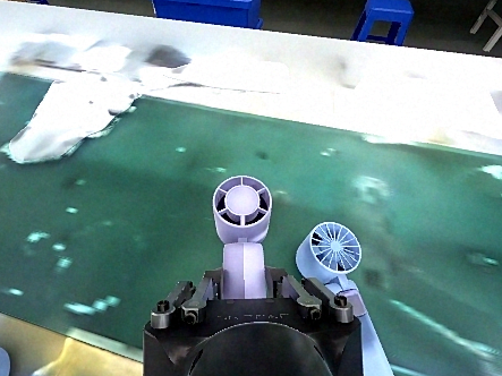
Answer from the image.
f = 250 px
What lateral correction lines the TCP up with the large white cloth at (50, 127), in centimeters?
Should be 31.9 cm to the left.
In gripper-forward terms, how far away is the large white cloth at (50, 127) from the tips, in centimeters?
Still 20.4 cm.
Self-check: in my camera frame, up or down to aim at the large white cloth at (50, 127)?
Go up to aim at the large white cloth at (50, 127).
